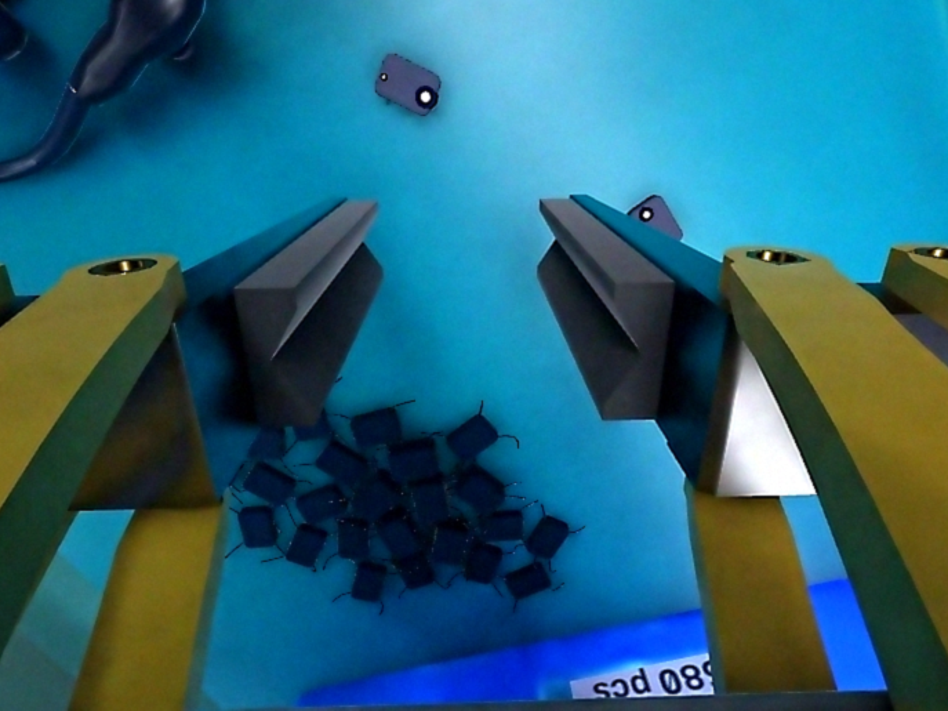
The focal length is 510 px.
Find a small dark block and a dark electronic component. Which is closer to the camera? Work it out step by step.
Small dark block: at (420, 100), depth ≈ 15.8 cm
Dark electronic component: at (474, 489), depth ≈ 20.1 cm
Compare the depths: 15.8 < 20.1
Closer: small dark block
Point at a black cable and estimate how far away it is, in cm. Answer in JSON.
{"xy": [140, 22], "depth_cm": 12.2}
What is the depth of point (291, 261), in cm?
7.4
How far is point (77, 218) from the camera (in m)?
0.171
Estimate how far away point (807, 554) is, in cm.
22.8
